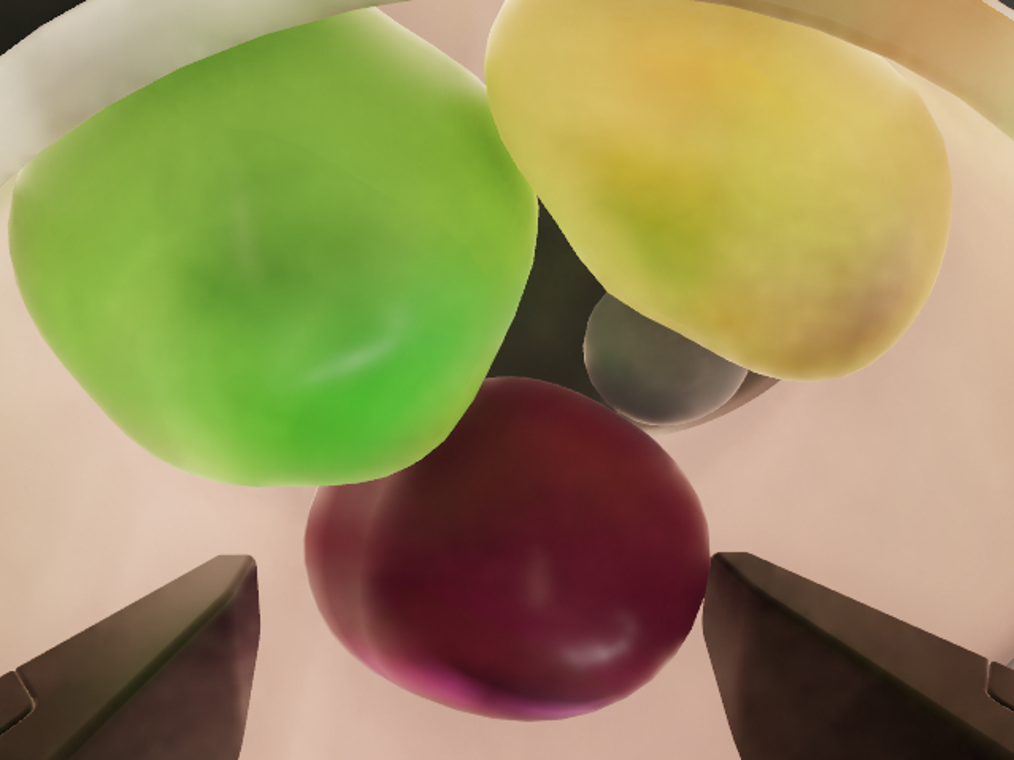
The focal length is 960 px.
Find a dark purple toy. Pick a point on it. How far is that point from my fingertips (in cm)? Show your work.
Where the fingertips would meet: at (483, 597), depth ≈ 11.1 cm
Dark purple toy: at (448, 556), depth ≈ 9.4 cm
Ahead = object depth - fingertip depth = 9.4 - 11.1 = -1.7 cm
Right of the fingertips ≈ -0.4 cm
Down from the fingertips ≈ -0.7 cm
Distance = sqrt(ahead^2 + right^2 + down^2) = sqrt((-1.7)^2 + (-0.4)^2 + (-0.7)^2) = 1.9 cm
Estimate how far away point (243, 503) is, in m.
0.14
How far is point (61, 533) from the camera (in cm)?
10.8
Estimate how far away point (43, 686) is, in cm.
7.1
